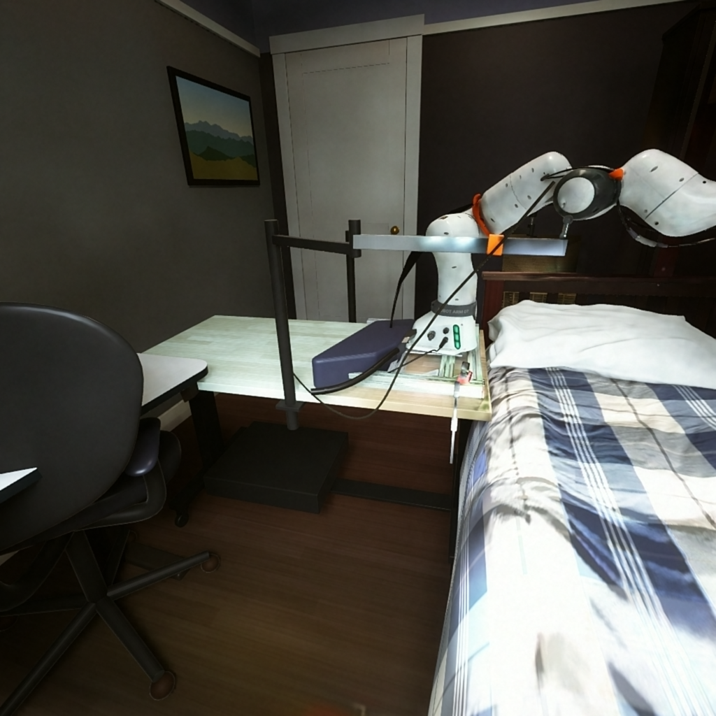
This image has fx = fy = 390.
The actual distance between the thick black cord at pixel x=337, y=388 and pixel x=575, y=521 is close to 571 mm.
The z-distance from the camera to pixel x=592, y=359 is 1156 mm.
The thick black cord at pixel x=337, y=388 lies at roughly 999 mm from the camera.
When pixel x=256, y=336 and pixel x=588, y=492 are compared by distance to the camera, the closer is pixel x=588, y=492.
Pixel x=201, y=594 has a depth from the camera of 1275 mm.
